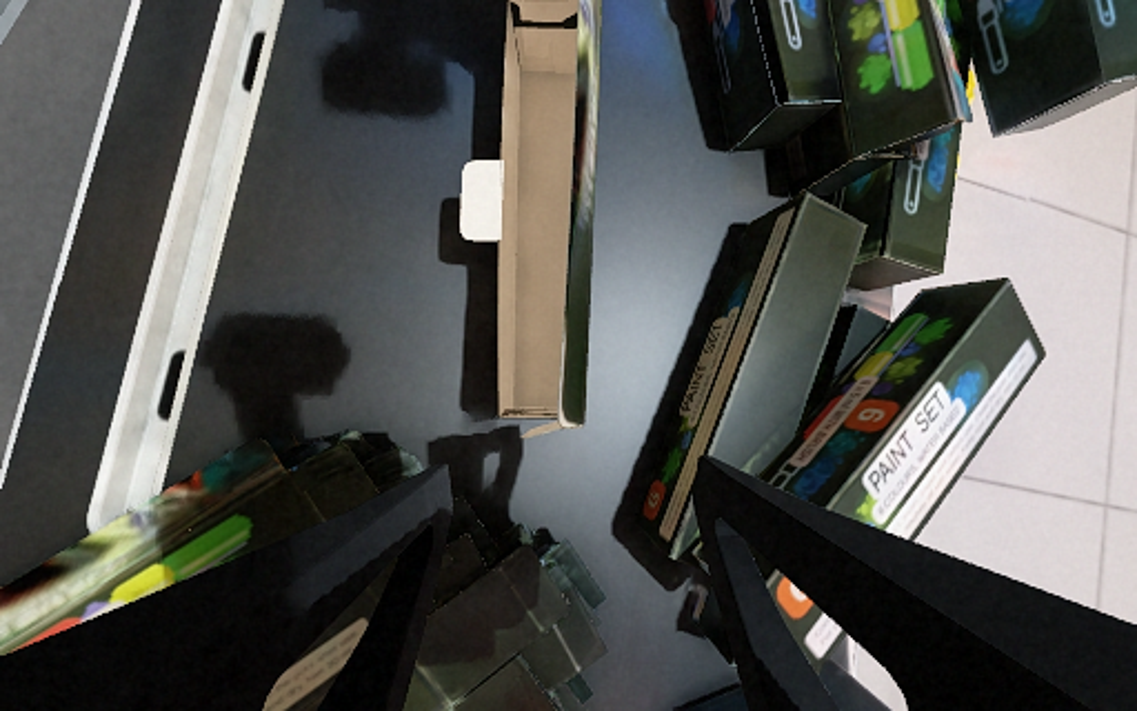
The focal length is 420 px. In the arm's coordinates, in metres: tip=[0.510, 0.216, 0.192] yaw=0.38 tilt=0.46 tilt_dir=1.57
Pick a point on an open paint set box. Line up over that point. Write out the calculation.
Open paint set box: at (536, 118)
Going straight down, the gripper lands at: (533, 431)
Gap right in the image ~ 0.001 m
Gap up in the image ~ 0.156 m
Image right, in the arm's axes = (cos(yaw), sin(yaw)) = (cos(0.38), sin(0.38)) = (0.929, 0.371)
Image up, in the arm's axes = (-sin(yaw), cos(yaw)) = (-0.371, 0.929)
Move = gap right * image right + gap up * image up = 0.001 * (0.929, 0.371) + 0.156 * (-0.371, 0.929) = (-0.057, 0.145) m
New position = tip + move = (0.510, 0.216) + (-0.057, 0.145) = (0.453, 0.361) m
Length of the move = sqrt((-0.057)**2 + 0.145**2) = 0.156 m
Lined up before moving (within 0.02 m)? 0.156 >= 0.02, so no
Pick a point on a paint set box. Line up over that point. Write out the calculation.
Paint set box: at (949, 334)
Going straight down, the gripper lands at: (533, 431)
Gap right in the image ~ 0.165 m
Gap up in the image ~ 0.043 m
Image right, in the arm's axes = (cos(yaw), sin(yaw)) = (cos(0.38), sin(0.38)) = (0.929, 0.371)
Image up, in the arm's axes = (-sin(yaw), cos(yaw)) = (-0.371, 0.929)
Move = gap right * image right + gap up * image up = 0.165 * (0.929, 0.371) + 0.043 * (-0.371, 0.929) = (0.137, 0.101) m
New position = tip + move = (0.510, 0.216) + (0.137, 0.101) = (0.647, 0.317) m
Length of the move = sqrt(0.137**2 + 0.101**2) = 0.170 m
Lined up before moving (within 0.02 m)? 0.170 >= 0.02, so no
